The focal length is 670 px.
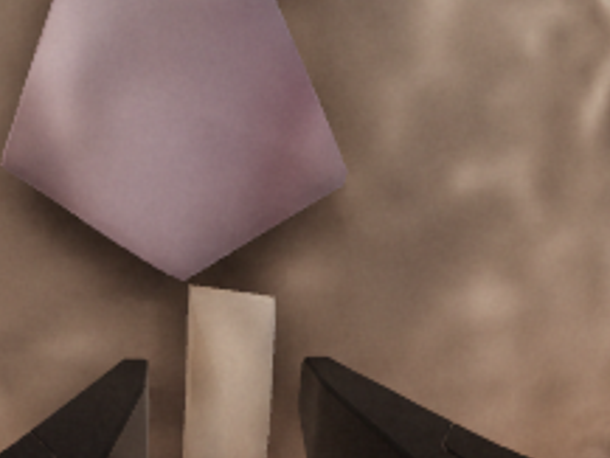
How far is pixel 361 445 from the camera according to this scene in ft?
0.27

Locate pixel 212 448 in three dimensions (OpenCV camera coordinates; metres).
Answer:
(-0.015, 0.037, 0.107)

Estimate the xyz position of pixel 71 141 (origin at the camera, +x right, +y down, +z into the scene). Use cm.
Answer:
(-3.2, -1.2, 8.7)

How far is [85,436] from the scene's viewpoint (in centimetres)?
7.0

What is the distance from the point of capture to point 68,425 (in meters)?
0.07

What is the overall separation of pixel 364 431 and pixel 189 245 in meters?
0.04

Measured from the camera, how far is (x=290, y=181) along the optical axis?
0.313 feet

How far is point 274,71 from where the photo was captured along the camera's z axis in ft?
0.30

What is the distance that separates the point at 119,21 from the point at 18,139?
22 mm

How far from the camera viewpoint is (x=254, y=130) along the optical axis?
0.09 m

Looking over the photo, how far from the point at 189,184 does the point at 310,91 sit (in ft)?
0.07

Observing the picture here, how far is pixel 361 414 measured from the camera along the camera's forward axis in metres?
0.08

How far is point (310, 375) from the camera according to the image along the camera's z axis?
10.2 centimetres
